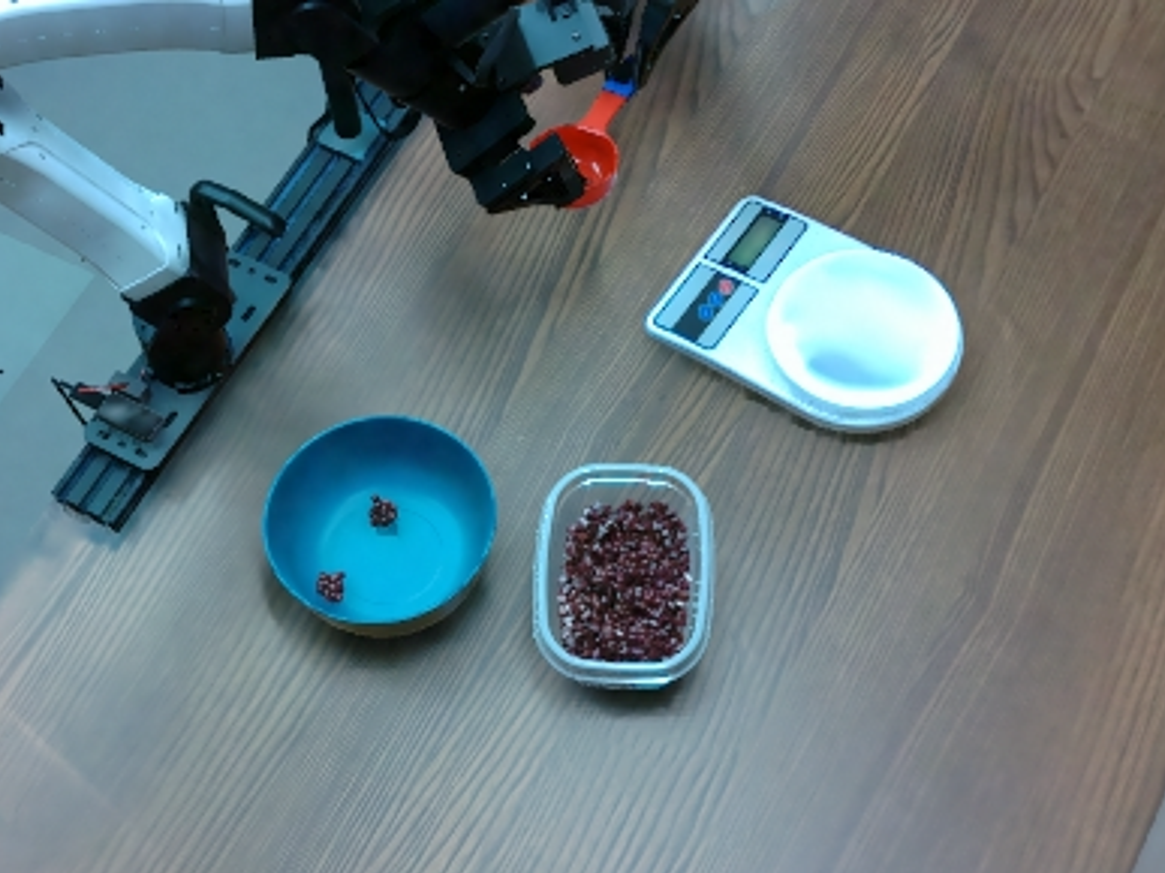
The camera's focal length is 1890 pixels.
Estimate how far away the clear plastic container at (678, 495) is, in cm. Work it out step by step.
Actual size ≈ 12.3 cm
Opposite edges: (532, 576), (712, 576)
Size in pixels = 712 - 532 = 180 px
Depth = focal length · actual size / size in pixels = 1890 · 12.3 / 180 = 129.2 cm
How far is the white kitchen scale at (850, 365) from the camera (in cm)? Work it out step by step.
Actual size ≈ 22.5 cm
Opposite edges: (696, 256), (949, 388)
Size in pixels = √((949 - 696)² + (388 - 256)²) = 285 px
Depth = focal length · actual size / size in pixels = 1890 · 22.5 / 285 = 149.2 cm
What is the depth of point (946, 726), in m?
1.304
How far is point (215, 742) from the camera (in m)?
1.347
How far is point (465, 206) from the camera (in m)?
1.554
